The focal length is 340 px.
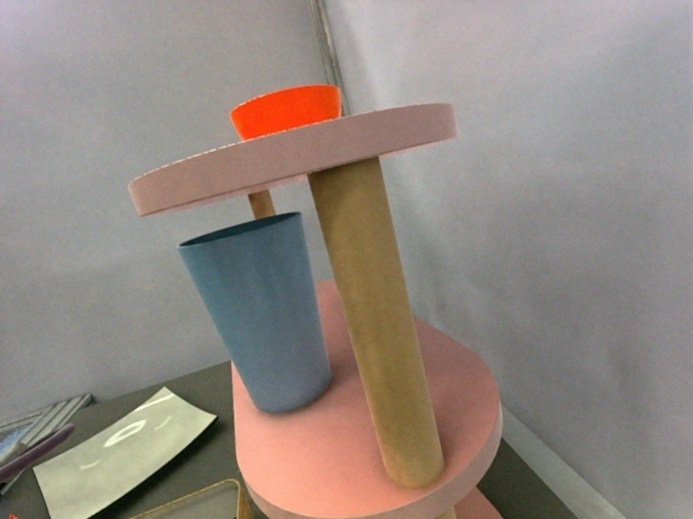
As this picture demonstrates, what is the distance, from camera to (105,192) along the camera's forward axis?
721 mm

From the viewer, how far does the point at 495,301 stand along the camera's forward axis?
41.7cm

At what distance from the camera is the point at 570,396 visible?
1.100 feet

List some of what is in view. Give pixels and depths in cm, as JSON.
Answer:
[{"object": "pink shelf", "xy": [392, 426], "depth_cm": 15.5}, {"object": "white square plate", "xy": [153, 447], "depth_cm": 54.0}, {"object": "tall blue cup", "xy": [237, 277], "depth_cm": 20.5}]

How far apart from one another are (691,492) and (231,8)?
0.956m

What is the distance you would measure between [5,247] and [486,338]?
0.931m

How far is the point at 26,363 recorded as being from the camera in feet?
2.468

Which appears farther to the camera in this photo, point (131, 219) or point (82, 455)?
point (131, 219)

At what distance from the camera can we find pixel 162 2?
67.9cm

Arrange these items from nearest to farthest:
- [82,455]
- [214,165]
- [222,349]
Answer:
[214,165]
[82,455]
[222,349]

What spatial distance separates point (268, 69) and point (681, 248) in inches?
30.26

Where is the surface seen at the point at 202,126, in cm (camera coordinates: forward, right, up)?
(73.6, -31.1, 28.7)

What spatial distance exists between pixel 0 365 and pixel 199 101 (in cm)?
71.8

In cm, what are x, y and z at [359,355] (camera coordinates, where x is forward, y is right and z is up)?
(15.1, 0.6, -4.2)

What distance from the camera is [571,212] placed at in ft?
0.892

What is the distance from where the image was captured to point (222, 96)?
2.405 feet

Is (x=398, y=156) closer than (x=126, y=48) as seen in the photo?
Yes

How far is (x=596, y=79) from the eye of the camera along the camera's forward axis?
8.79 inches
